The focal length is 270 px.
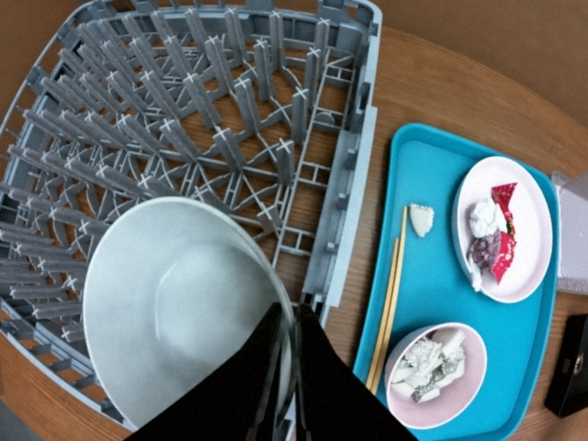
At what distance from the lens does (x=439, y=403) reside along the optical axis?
222 millimetres

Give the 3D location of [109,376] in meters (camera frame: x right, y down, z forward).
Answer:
(-0.098, 0.083, 0.103)

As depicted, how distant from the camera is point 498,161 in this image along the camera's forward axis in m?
0.278

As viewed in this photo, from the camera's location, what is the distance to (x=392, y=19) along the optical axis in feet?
1.053

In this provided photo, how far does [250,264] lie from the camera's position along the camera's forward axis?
13.7cm

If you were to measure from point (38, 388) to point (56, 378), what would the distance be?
9.38 inches

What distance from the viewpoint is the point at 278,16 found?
8.77 inches

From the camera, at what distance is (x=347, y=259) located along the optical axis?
6.99 inches

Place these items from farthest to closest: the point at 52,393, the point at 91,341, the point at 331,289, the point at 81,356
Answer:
the point at 52,393, the point at 81,356, the point at 331,289, the point at 91,341

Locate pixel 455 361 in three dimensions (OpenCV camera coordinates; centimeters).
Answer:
(17.2, 15.0, 22.3)

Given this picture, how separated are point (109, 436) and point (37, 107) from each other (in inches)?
19.68

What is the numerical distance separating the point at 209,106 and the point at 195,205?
20.6 centimetres

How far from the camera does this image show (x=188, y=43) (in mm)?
330

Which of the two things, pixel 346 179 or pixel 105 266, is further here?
pixel 346 179

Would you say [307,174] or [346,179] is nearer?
[346,179]

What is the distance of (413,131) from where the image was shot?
28.6 centimetres

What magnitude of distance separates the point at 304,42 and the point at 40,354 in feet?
1.655
